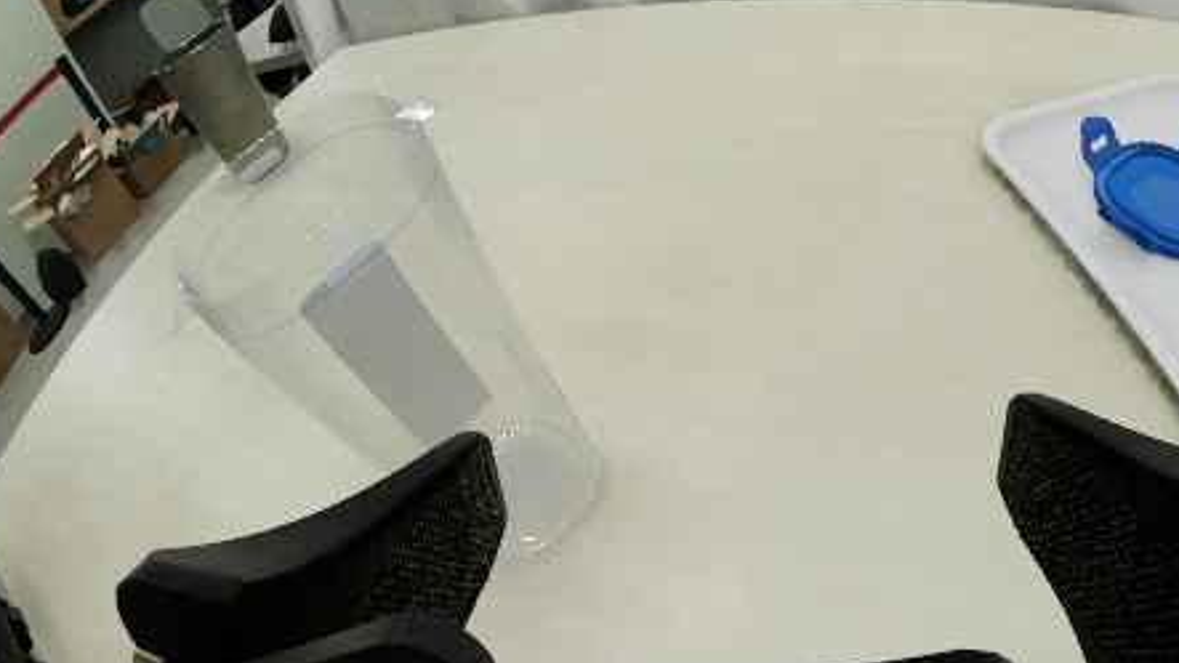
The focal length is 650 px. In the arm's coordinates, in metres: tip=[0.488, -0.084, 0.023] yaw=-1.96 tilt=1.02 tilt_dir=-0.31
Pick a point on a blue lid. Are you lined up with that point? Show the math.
Blue lid: at (1169, 198)
Spot straight below the gripper: (795, 612)
Error right in the picture ≈ 0.227 m
Error up in the picture ≈ 0.163 m
Picture right, in the arm's axes = (cos(yaw), sin(yaw)) = (cos(-1.96), sin(-1.96)) = (-0.379, -0.925)
Picture up, in the arm's axes = (-sin(yaw), cos(yaw)) = (0.925, -0.379)
Move = error right × picture right + error up × picture up = 0.227 × (-0.379, -0.925) + 0.163 × (0.925, -0.379) = (0.065, -0.272) m
New position = tip + move = (0.488, -0.084) + (0.065, -0.272) = (0.553, -0.356) m
Length of the move = √(0.065² + (-0.272)²) = 0.280 m
Lined up (within 0.02 m)? 0.280 ≥ 0.02, so no
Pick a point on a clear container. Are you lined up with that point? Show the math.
Clear container: at (302, 262)
Spot straight below the gripper: (795, 612)
Error right in the picture ≈ -0.082 m
Error up in the picture ≈ 0.029 m
Picture right, in the arm's axes = (cos(yaw), sin(yaw)) = (cos(-1.96), sin(-1.96)) = (-0.379, -0.925)
Picture up, in the arm's axes = (-sin(yaw), cos(yaw)) = (0.925, -0.379)
Move = error right × picture right + error up × picture up = -0.082 × (-0.379, -0.925) + 0.029 × (0.925, -0.379) = (0.058, 0.065) m
New position = tip + move = (0.488, -0.084) + (0.058, 0.065) = (0.546, -0.019) m
Length of the move = √(0.058² + 0.065²) = 0.087 m
Lined up (within 0.02 m)? 0.087 ≥ 0.02, so no
